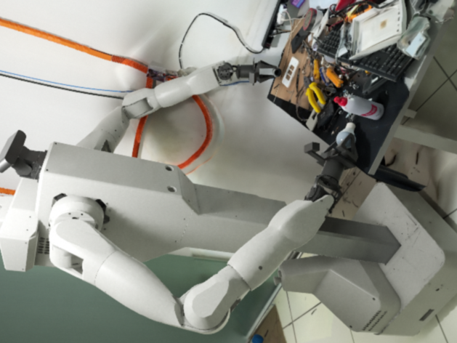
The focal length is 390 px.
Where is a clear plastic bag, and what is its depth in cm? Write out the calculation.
Location: (419, 39)
Edge pixels: (406, 54), (427, 17)
Span in the image = √((427 − 406)² + (54 − 17)²) = 43 px
True span ≈ 10.5 cm
Depth = focal length × true span ÷ span in the image = 390 × 10.5 ÷ 43 = 95.2 cm
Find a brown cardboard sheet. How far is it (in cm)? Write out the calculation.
Location: (286, 97)
Edge pixels: (282, 98), (301, 53)
Span in the image = √((301 − 282)² + (98 − 53)²) = 49 px
True span ≈ 20.3 cm
Depth = focal length × true span ÷ span in the image = 390 × 20.3 ÷ 49 = 161.6 cm
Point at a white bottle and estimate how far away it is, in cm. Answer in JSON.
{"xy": [375, 108], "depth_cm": 107.9}
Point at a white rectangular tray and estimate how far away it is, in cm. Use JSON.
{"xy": [386, 25], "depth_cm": 109.9}
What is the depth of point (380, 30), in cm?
110.7
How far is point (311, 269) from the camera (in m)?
1.647
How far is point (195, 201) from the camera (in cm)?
132.7
